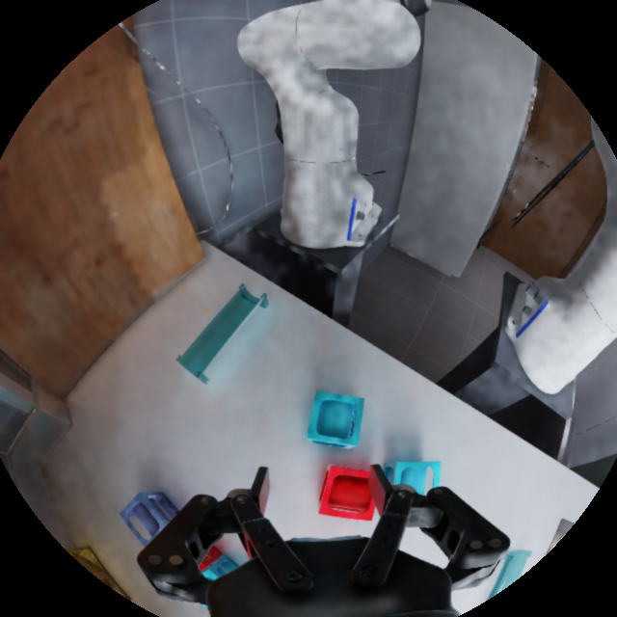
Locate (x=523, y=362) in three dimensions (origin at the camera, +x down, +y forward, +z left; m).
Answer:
(0.078, 0.233, -0.308)

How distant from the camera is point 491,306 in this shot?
1325 millimetres

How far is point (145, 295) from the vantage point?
31.0 cm

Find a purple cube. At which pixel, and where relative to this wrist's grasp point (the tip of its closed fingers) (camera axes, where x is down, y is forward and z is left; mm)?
(147, 510), offset (78, -9, 163)

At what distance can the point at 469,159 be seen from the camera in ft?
2.89

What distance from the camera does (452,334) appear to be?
1.21m

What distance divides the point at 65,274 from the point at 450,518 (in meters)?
0.42

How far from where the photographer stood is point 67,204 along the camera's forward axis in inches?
6.20

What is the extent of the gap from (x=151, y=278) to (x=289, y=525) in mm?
374

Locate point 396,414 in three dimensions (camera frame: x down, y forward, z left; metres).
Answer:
(0.116, 0.229, -0.097)

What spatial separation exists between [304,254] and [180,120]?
0.32 metres

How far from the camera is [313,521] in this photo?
16.3 cm

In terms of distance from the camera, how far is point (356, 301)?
1.36m

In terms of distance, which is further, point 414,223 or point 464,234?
point 414,223

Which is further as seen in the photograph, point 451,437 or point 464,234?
point 464,234

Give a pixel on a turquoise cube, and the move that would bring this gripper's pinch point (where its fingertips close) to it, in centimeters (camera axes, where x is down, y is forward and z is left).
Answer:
(335, 421), offset (-1.5, 5.5, -1.7)

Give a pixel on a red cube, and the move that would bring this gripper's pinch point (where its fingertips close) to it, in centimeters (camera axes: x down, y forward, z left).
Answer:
(348, 481), offset (3.1, 2.4, -2.6)

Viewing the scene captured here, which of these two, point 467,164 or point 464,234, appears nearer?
point 467,164

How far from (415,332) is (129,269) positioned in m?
1.30

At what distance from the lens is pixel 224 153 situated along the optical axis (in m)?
0.37

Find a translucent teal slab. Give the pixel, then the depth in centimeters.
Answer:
(242, 308), 31.4 centimeters
